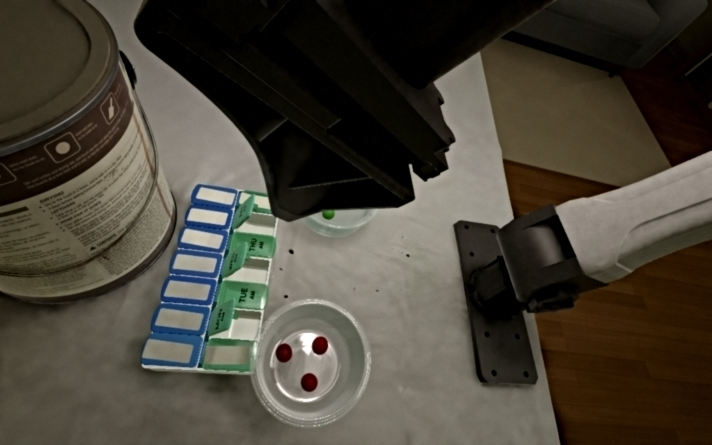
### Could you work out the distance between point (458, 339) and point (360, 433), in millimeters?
145 mm

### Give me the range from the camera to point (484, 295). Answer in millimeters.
379 mm

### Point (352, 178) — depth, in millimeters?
125 mm

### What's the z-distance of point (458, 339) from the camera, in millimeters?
378 mm

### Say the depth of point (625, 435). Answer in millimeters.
1158 mm

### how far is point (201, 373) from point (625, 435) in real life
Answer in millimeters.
1497 mm

